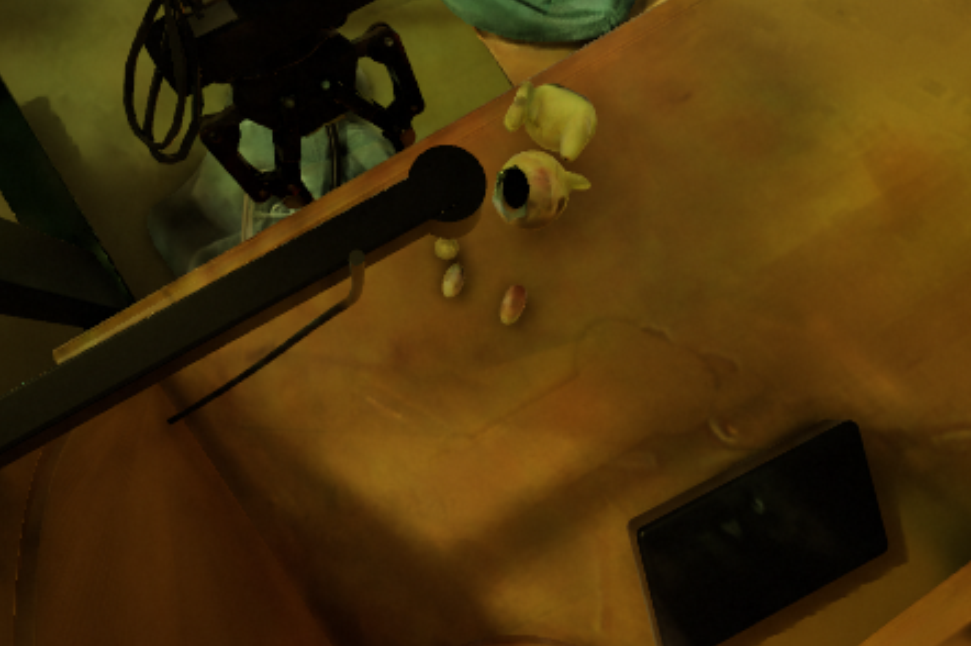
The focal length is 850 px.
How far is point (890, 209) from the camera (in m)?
0.576
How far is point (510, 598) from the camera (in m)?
0.525
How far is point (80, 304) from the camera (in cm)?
97.9
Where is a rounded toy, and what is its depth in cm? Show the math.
Pixel: (537, 108)
Endpoints: (515, 96), (592, 138)
Apparent size = √((592 - 515)² + (138 - 96)²) = 88 px
Real size ≈ 4.9 cm
Distance from the camera = focal length · real size / apparent size = 850 · 4.9 / 88 = 47.3 cm
